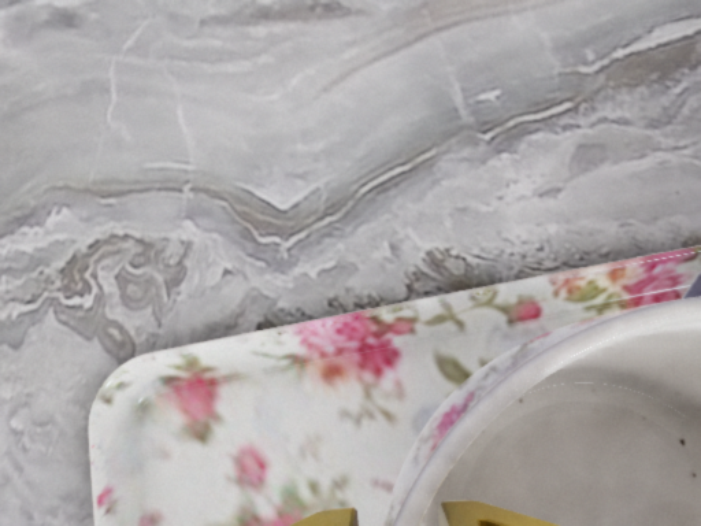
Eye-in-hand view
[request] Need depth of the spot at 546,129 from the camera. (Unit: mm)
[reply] 235 mm.
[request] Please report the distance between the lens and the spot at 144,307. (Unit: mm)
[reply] I'd say 231 mm.
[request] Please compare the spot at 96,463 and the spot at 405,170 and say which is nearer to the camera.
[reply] It's the spot at 96,463.
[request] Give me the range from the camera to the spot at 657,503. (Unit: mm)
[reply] Approximately 136 mm.
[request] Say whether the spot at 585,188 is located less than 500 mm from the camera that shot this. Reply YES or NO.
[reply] YES
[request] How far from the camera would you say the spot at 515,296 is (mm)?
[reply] It's roughly 209 mm from the lens.
